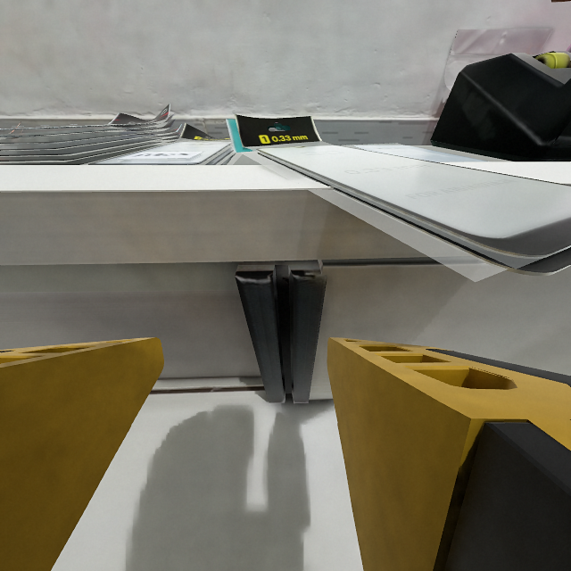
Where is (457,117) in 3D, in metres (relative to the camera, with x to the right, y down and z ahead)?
(0.199, -0.194, 0.212)

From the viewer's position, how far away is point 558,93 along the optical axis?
0.136m

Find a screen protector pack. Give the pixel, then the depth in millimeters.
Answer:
[434,200], 51 millimeters

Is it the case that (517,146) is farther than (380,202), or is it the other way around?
(517,146)

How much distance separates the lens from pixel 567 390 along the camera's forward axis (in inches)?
0.87

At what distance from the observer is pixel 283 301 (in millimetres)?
114

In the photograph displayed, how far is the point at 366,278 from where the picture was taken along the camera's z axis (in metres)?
0.093

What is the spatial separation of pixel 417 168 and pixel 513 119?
7.07 inches

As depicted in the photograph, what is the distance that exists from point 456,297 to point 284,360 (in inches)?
5.07

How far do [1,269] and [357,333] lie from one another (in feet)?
0.722

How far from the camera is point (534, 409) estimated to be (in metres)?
0.018

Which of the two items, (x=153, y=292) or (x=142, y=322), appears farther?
(x=142, y=322)

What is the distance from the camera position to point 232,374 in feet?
0.720

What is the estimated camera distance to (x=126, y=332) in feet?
0.508

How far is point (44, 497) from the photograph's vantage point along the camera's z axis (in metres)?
0.039

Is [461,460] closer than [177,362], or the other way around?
[461,460]

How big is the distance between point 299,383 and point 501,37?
1.882 ft

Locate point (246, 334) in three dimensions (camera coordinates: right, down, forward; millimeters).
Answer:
(-34, 43, 162)
